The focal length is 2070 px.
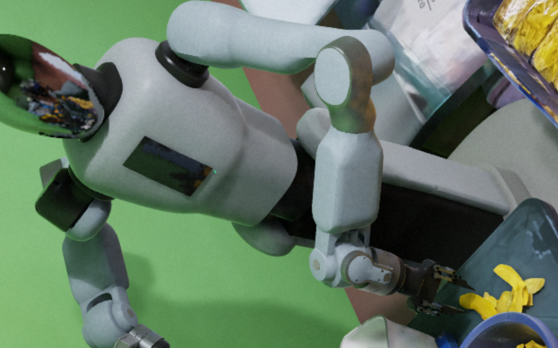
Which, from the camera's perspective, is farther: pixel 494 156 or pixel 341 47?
pixel 494 156

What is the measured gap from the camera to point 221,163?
360.6 centimetres

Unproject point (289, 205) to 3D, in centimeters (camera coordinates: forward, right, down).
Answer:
(379.4, 1.9, 5.7)

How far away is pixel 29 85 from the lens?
339.2 cm

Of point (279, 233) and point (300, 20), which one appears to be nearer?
point (279, 233)

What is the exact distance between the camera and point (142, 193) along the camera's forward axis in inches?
142.22

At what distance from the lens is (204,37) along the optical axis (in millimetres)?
3469

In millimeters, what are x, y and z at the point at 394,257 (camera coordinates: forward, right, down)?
(3514, 196, 142)

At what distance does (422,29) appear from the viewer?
4.550 m

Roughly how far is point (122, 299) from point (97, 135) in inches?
16.34

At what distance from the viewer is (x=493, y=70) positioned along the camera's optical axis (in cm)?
455.5

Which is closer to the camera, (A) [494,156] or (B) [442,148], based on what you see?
(A) [494,156]

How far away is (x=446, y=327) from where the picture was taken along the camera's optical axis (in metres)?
3.715

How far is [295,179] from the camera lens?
148.09 inches

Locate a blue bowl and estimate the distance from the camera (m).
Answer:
[520,327], 3.393 m

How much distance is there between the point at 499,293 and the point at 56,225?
2.612ft

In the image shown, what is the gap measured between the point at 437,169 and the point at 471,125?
72.2cm

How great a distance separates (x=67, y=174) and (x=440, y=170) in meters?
0.784
